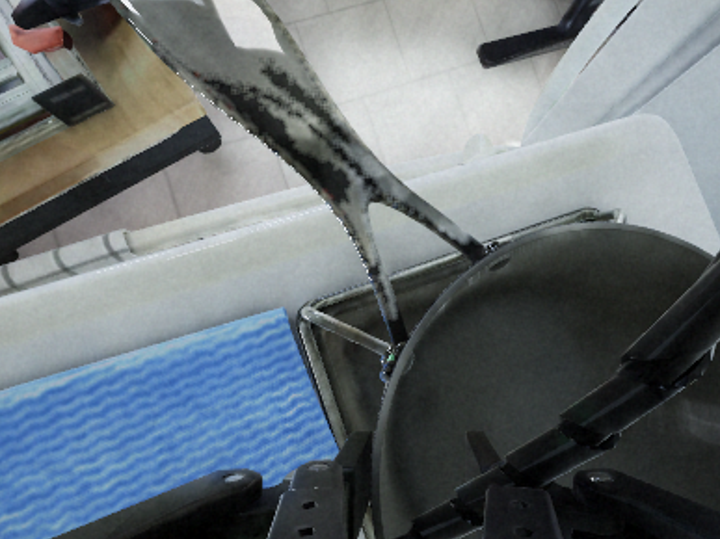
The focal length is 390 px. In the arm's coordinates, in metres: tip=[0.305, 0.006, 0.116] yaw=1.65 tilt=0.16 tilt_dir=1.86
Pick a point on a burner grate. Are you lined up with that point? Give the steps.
Burner grate: at (306, 335)
Going straight down, the gripper lands at: (400, 425)
Gap right in the picture ~ -0.052 m
Gap up in the picture ~ 0.045 m
Picture right, in the arm's axes = (cos(yaw), sin(yaw)) = (cos(1.65), sin(1.65)) = (-0.079, 0.997)
Picture up, in the arm's axes = (-sin(yaw), cos(yaw)) = (-0.997, -0.079)
Move = gap right * picture right + gap up * picture up = -0.052 * (-0.079, 0.997) + 0.045 * (-0.997, -0.079) = (-0.041, -0.055) m
Target = tip + move = (0.305, 0.006) + (-0.041, -0.055) = (0.264, -0.049) m
Length of the move = sqrt((-0.041)**2 + (-0.055)**2) = 0.069 m
Lined up (within 0.02 m)? 0.069 >= 0.02, so no
